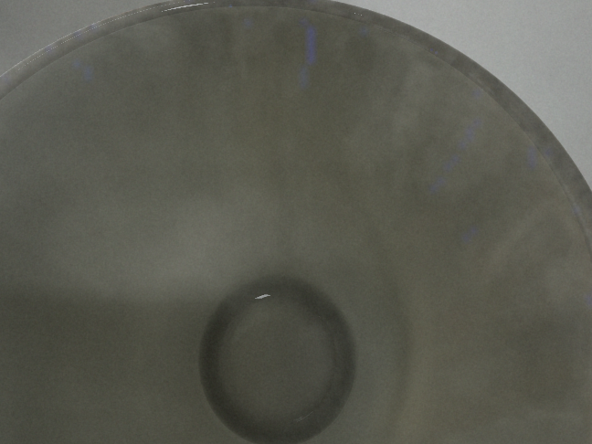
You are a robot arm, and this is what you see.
> Give me the depth of the spot at pixel (x=101, y=178).
1) 13 cm
2) 7 cm
2)
> Camera distance of the spot at pixel (x=168, y=132)?
1) 7 cm
2) 3 cm
1)
> what depth is the spot at pixel (x=69, y=289) at
1) 7 cm
2) 18 cm
3) 9 cm
4) 13 cm
1)
> Estimate depth: the spot at pixel (x=564, y=248).
1) 4 cm
2) 3 cm
1)
